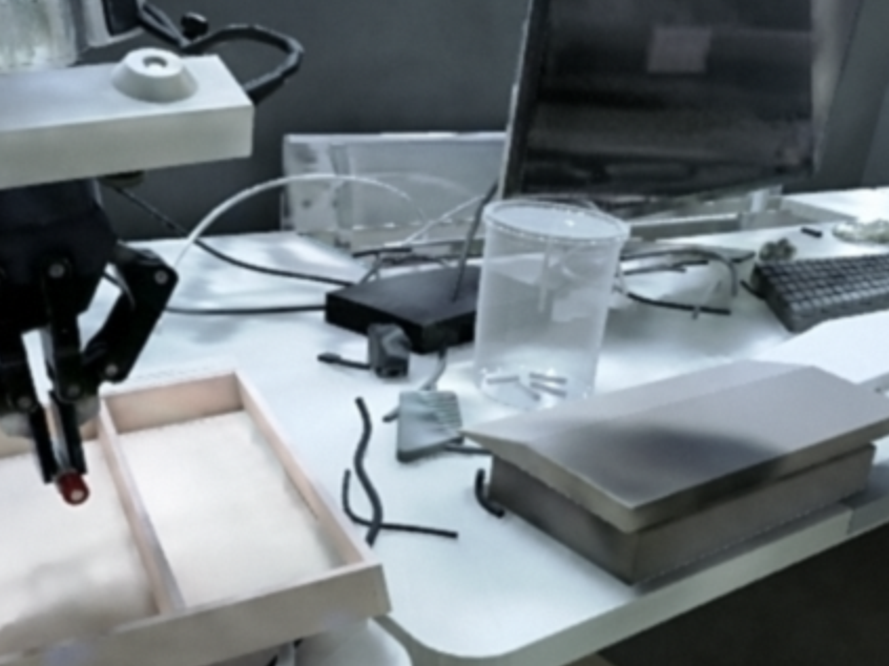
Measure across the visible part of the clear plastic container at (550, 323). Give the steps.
Real span: about 9.5 cm
Edge pixels: (477, 313), (602, 330)
Apparent span = sqrt((602 - 477)^2 + (330 - 313)^2) = 126 px
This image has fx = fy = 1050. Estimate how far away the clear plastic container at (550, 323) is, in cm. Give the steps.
Distance = focal length * real span / apparent span = 1050 * 9.5 / 126 = 79.2 cm
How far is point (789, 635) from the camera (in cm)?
187.7
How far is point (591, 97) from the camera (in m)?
0.93
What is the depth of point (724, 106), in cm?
110.9
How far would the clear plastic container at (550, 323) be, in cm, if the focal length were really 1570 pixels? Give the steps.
Distance = focal length * real span / apparent span = 1570 * 9.5 / 126 = 118.4 cm
